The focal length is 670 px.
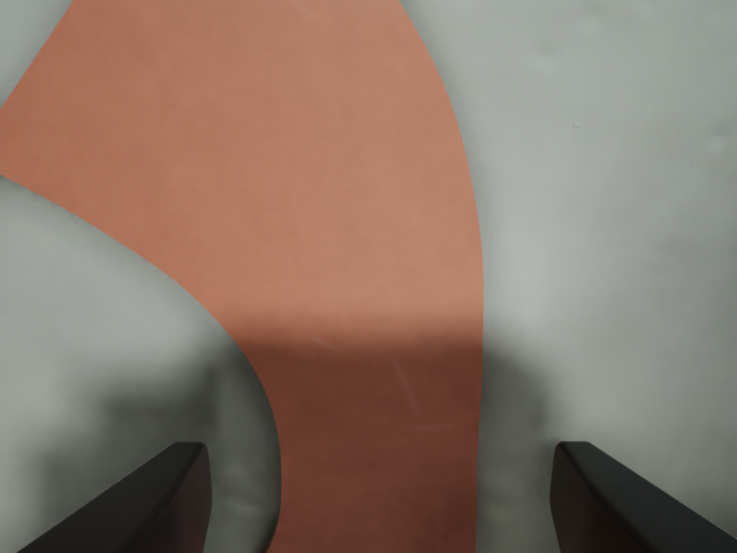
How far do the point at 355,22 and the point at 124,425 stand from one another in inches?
2.57

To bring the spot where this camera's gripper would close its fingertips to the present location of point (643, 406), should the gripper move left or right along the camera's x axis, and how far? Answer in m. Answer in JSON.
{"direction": "right", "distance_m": 0.038}

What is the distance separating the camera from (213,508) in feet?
0.340

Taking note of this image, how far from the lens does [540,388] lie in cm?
9.6

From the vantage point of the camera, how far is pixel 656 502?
7.1 centimetres

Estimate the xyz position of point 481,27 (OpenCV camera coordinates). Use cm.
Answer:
(1.4, -3.0, 8.1)

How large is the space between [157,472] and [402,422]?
0.034 meters

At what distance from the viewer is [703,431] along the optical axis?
0.098 m

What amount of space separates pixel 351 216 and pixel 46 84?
40mm

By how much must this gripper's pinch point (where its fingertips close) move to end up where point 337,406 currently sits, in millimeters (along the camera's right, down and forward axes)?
(-6, -9, 4)

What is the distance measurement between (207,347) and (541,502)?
0.055 meters

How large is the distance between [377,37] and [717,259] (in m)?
0.054

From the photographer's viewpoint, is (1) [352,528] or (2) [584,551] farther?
(1) [352,528]

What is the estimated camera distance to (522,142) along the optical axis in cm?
8.5

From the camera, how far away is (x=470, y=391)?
93 mm

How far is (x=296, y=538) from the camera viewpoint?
102 millimetres

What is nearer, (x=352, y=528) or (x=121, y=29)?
(x=121, y=29)

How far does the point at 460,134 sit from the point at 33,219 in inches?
2.23

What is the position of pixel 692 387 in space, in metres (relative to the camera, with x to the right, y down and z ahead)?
(0.046, 0.016, 0.096)

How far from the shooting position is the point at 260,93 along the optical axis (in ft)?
0.265

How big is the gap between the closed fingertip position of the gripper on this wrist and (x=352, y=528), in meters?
0.016

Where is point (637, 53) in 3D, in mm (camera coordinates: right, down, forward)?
(33, -27, 82)

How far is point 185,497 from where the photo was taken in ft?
0.255
